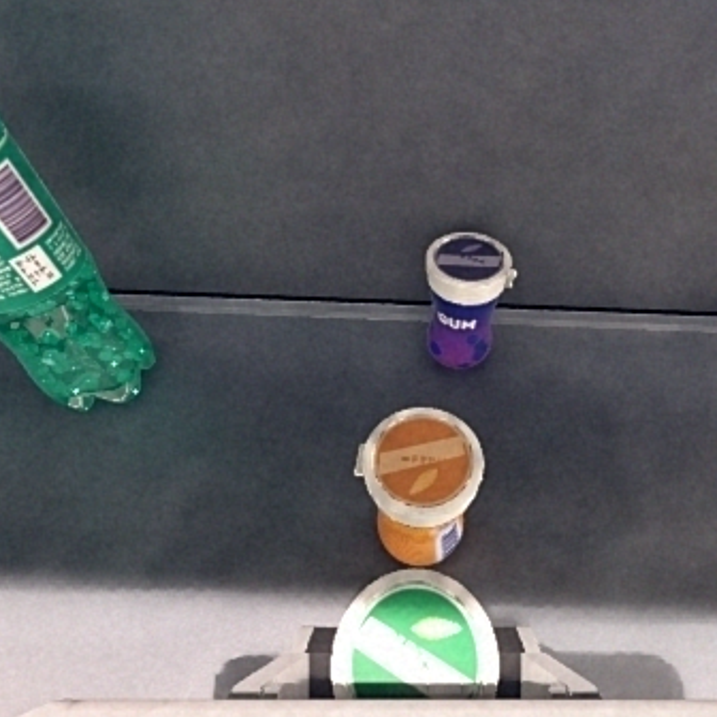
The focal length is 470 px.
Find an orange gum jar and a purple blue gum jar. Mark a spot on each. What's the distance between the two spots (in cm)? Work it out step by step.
Orange gum jar: pixel (412, 444), depth ≈ 20.2 cm
Purple blue gum jar: pixel (474, 293), depth ≈ 26.7 cm
Gap across the image ≈ 8.2 cm
Depth gap = 26.7 - 20.2 = 6.5 cm
Total distance = sqrt(gap across the image^2 + depth gap^2) = sqrt(8.2^2 + 6.5^2) = 10.5 cm
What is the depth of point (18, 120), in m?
0.261
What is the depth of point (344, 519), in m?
0.266
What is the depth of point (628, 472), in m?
0.286
